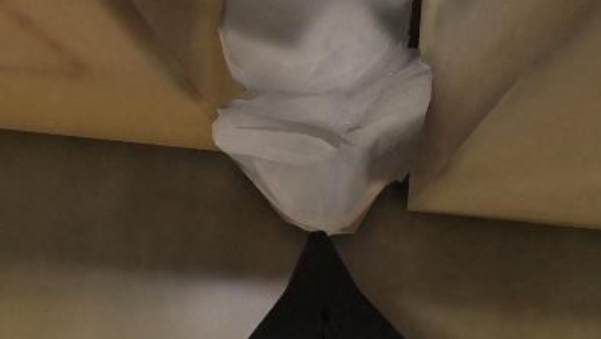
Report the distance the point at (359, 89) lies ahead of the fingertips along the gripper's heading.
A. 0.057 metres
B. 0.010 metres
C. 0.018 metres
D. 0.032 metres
D
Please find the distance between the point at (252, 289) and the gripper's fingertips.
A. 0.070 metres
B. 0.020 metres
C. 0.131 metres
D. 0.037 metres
D
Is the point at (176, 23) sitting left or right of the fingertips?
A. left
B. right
A
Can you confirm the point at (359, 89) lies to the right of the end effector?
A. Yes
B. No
A
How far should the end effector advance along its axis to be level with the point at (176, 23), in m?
0.006 metres
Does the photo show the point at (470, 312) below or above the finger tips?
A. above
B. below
B
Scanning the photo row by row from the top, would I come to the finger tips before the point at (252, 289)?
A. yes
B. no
A
